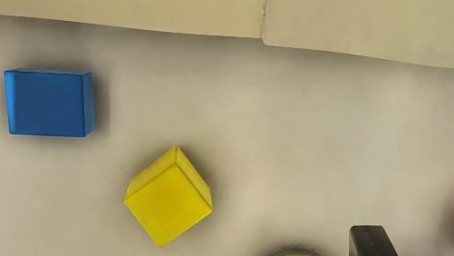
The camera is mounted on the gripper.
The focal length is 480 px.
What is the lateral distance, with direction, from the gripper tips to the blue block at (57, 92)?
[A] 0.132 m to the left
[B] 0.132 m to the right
A
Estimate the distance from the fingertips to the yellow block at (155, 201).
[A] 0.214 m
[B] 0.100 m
B
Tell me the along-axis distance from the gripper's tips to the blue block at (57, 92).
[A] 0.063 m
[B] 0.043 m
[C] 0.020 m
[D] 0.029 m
A
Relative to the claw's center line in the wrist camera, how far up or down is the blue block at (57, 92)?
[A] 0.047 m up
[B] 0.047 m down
A
